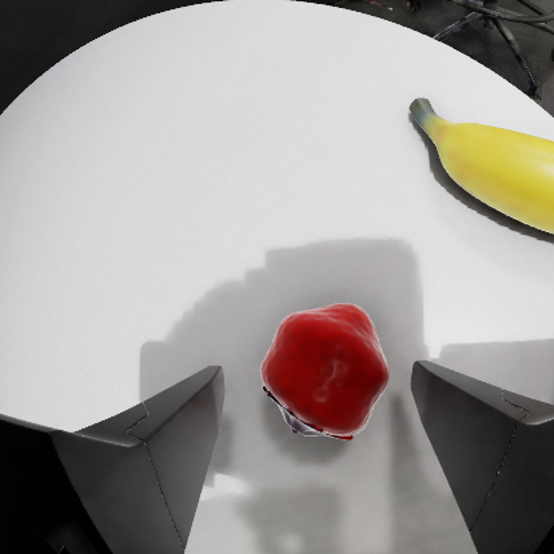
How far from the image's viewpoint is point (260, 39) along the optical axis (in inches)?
7.18

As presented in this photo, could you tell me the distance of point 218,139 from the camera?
0.17 m

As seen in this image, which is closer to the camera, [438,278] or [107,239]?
[438,278]

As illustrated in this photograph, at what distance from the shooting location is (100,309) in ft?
0.58

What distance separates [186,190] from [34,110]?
28.1 cm

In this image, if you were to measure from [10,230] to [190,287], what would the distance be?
0.22 m

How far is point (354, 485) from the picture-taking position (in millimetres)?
117

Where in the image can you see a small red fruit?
(318, 350)

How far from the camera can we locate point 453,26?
76.3cm

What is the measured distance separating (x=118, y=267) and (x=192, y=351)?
6.9 cm

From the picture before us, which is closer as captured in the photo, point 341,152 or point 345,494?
point 345,494

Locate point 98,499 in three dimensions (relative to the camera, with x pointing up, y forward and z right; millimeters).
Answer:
(-33, 38, -27)

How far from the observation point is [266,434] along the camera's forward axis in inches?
5.24

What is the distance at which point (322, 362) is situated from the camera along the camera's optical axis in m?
0.09

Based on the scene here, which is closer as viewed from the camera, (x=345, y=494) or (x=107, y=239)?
(x=345, y=494)

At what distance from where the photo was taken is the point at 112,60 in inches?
9.39

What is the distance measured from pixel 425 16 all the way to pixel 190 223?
4.667 feet

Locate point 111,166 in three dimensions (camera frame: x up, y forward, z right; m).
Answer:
(0.072, 0.199, -0.110)

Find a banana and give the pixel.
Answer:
(541, 179)
